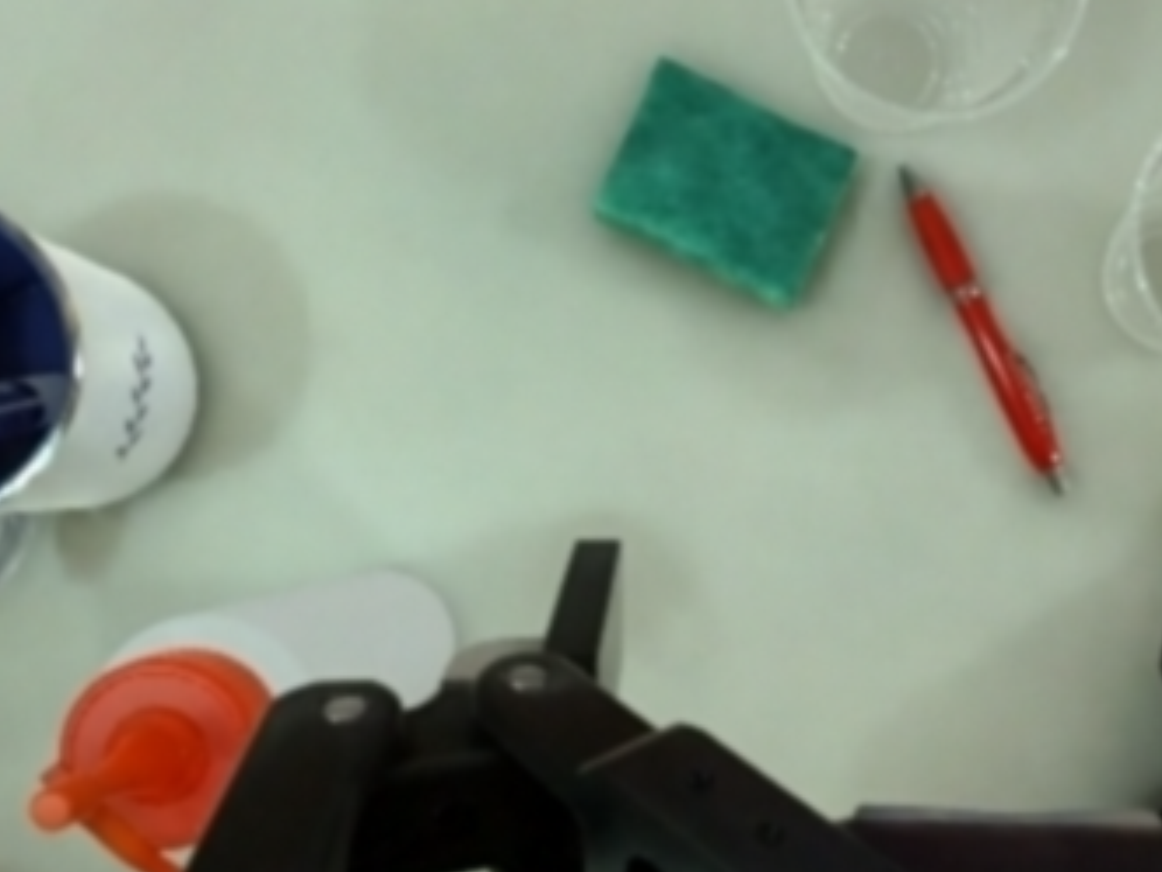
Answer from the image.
Operator: How broad is the green sponge at column 743, row 187, in centimetres? Roughly is fine.
Robot: About 8cm.
Operator: Tell me the distance from the viewpoint to the red pen at column 1041, row 432. (in centimetres) Roughly is fine.
Robot: Roughly 38cm.
Operator: What's the camera depth reading for the green sponge at column 743, row 187, in centimetres? Roughly is fine.
Robot: Somewhere near 36cm.
